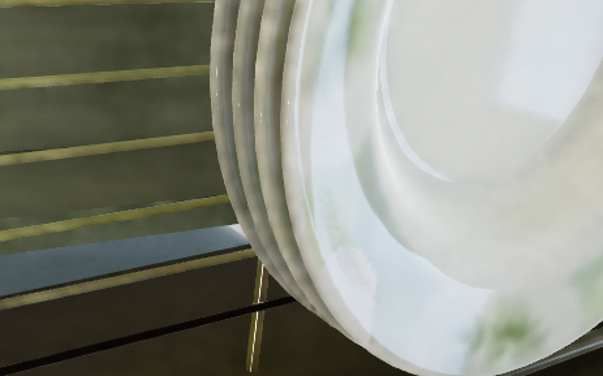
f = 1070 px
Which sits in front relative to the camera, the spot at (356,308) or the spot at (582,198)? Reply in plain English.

The spot at (356,308) is nearer the lens.

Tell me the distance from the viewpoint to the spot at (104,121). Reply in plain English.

I'd estimate 0.353 m.

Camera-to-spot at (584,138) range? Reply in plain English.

Looks like 0.341 m.

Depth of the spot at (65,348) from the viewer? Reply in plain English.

Roughly 0.350 m.

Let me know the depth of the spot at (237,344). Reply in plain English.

About 0.364 m from the camera.

